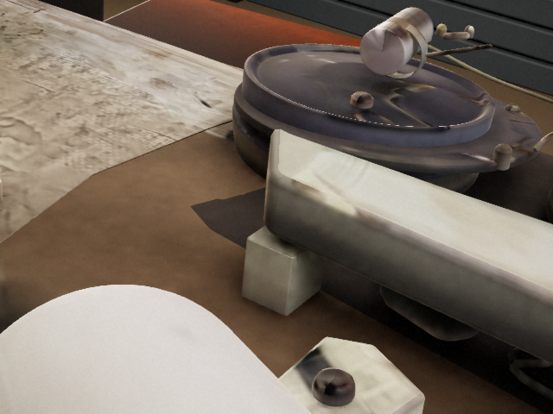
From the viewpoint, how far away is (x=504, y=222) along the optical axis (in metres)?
0.468

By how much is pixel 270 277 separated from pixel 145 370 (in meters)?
0.188

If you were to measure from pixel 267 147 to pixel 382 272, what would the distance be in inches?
6.19

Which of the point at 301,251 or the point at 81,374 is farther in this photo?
the point at 301,251

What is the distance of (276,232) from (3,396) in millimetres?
184

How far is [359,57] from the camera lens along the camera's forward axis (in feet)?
2.254

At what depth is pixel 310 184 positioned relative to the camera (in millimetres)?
475

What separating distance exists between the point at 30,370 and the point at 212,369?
0.054 m

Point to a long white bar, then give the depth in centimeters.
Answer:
[506,260], 44.0 centimeters

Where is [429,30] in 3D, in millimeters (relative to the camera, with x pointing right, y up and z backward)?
(85, 99, -633)

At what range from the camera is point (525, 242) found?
1.492ft

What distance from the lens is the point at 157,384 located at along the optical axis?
30.7 cm

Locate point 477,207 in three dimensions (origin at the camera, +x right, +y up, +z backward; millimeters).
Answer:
(85, 0, -477)

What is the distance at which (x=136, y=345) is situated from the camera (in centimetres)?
32.6

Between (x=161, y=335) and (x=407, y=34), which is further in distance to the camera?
(x=407, y=34)

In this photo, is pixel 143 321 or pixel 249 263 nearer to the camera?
pixel 143 321

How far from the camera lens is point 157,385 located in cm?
30.7

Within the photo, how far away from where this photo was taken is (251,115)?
599 millimetres

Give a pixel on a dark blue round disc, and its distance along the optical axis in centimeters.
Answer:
(441,115), 60.7 centimeters
